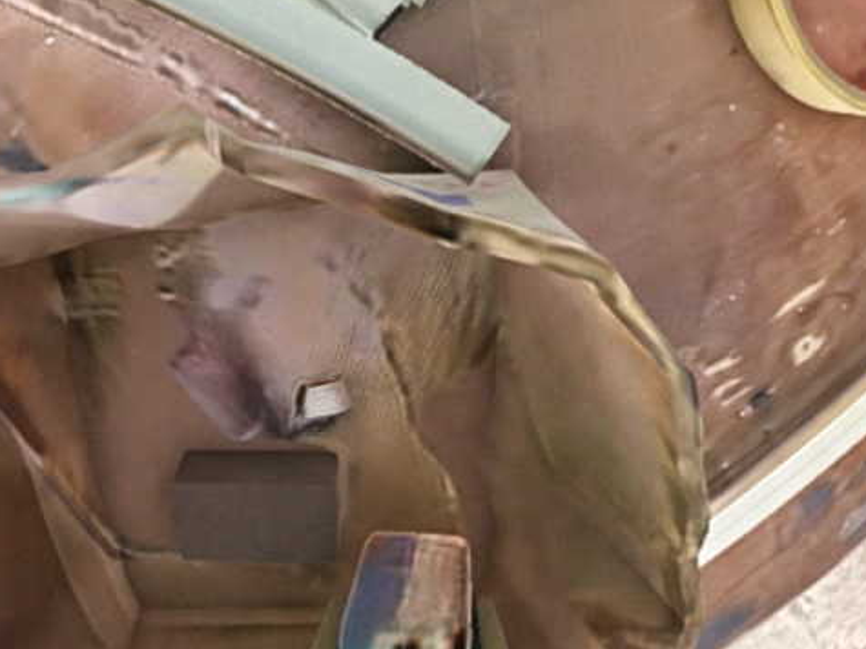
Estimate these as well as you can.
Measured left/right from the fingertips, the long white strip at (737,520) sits 13.3 cm right.
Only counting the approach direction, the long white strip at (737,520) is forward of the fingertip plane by 7.5 cm.
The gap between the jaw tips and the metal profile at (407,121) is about 13.4 cm.
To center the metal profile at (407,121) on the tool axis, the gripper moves 0.1 cm left and 13.4 cm up.
